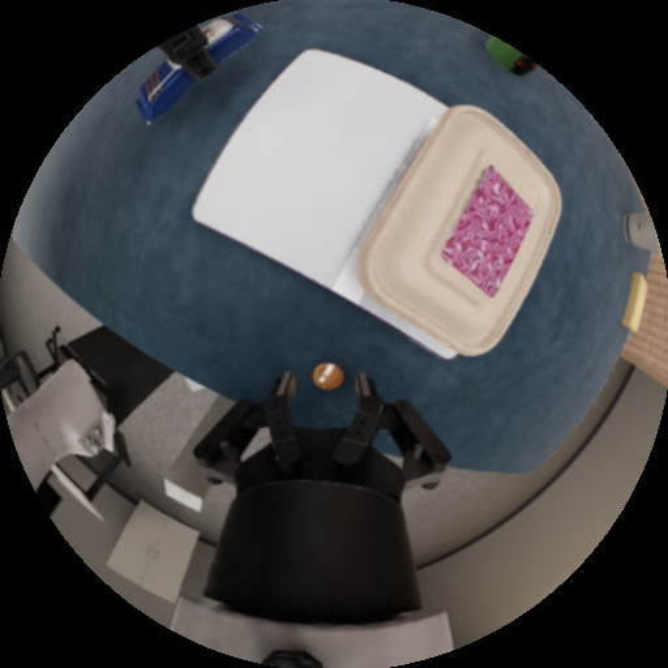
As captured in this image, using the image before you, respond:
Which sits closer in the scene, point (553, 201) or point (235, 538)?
point (235, 538)

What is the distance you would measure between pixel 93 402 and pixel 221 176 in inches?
15.87

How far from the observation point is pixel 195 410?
1.149 meters

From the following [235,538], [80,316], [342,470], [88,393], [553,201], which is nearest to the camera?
[235,538]

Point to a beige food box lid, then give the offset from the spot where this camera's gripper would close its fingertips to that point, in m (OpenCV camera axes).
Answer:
[409, 261], offset (0.056, -0.089, -0.050)

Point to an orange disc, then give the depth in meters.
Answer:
[330, 379], 0.219 meters

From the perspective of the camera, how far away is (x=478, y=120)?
0.100m

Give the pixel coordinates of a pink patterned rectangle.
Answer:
(472, 244)

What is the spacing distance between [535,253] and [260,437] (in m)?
1.387

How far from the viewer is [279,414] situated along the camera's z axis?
0.127 meters

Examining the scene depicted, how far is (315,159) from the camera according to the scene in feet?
0.512

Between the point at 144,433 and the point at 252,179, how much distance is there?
2.013 m

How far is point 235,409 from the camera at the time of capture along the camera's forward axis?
13.6 cm

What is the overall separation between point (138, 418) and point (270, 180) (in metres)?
1.895

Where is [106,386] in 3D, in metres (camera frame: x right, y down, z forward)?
(-0.382, 0.089, 0.251)

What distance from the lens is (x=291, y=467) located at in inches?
3.62

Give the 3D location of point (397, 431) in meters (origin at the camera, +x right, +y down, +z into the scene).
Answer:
(0.043, 0.066, 0.144)

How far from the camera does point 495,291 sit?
144 millimetres

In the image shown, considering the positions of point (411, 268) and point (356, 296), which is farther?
point (356, 296)

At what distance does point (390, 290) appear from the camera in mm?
150
